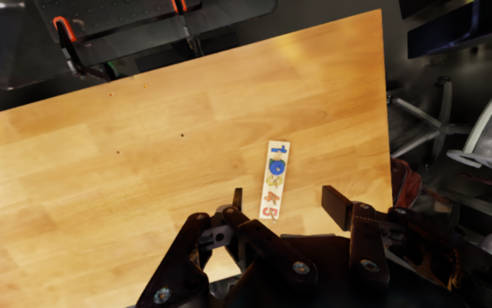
What lateral offset do the fingertips have to make up to be aligned with the point at column 187, row 64? Say it as you would aloud.
Left by one hundred sixty-three millimetres
Shift the hand to face the point at column 329, row 130: how much over and up or down? Say it as you would aloud.
Right by one hundred eighty-one millimetres and up by forty-one millimetres
I need the approach-axis distance from the fingertips to the point at column 187, row 64. Say it as you would aloud.
Two hundred fifty-three millimetres
Distance from the end of the fingers to the point at column 371, row 161, please. Say it as you would aloud.
Four hundred thirty-two millimetres
Is moving up or moving down in the wrist cam view what aims the gripper at the point at column 187, row 64?
Up
